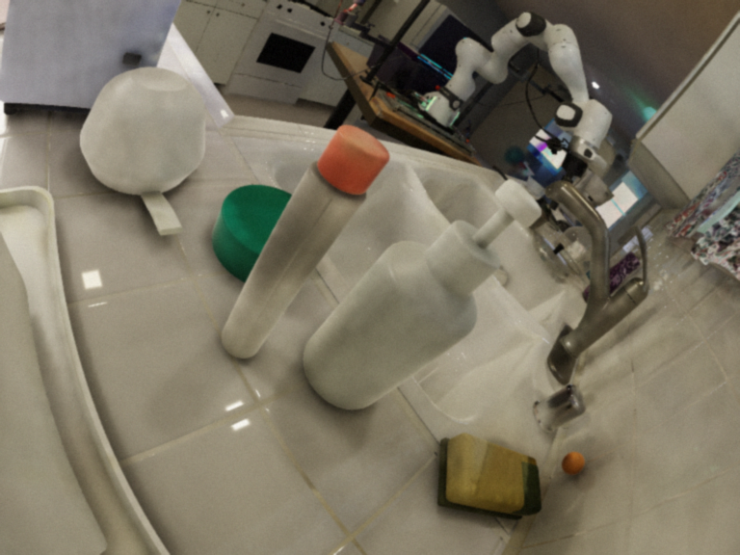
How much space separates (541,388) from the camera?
0.439 m

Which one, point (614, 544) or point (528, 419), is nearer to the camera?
point (614, 544)

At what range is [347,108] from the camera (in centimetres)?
220.1

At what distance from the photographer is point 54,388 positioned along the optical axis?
13.4cm

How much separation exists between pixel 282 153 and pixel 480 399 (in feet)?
1.372

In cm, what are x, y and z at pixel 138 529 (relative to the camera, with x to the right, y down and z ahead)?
(-12.0, 13.1, 11.8)

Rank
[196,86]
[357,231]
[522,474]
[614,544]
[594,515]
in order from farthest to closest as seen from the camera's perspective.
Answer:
1. [357,231]
2. [196,86]
3. [522,474]
4. [594,515]
5. [614,544]

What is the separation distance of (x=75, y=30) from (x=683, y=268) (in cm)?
100.0

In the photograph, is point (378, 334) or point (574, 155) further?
point (574, 155)

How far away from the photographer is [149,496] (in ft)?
0.454

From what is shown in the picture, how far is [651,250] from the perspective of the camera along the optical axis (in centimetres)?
87.7

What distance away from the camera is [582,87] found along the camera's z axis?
0.857m

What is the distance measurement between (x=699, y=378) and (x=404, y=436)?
312mm

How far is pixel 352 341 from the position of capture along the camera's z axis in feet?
0.700

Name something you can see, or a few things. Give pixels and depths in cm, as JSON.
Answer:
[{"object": "yellow sponge", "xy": [482, 484], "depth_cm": 23.4}, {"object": "multicoloured patterned fabric", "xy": [705, 198], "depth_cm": 58.7}, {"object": "tube", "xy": [353, 169], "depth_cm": 13.5}, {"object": "white rounded utensil", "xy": [152, 137], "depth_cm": 22.5}, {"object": "white bottle", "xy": [424, 305], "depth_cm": 18.3}]

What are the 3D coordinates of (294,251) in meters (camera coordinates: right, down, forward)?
(-0.036, -0.012, 0.163)

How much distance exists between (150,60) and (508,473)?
0.525 meters

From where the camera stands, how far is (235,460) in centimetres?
18.4
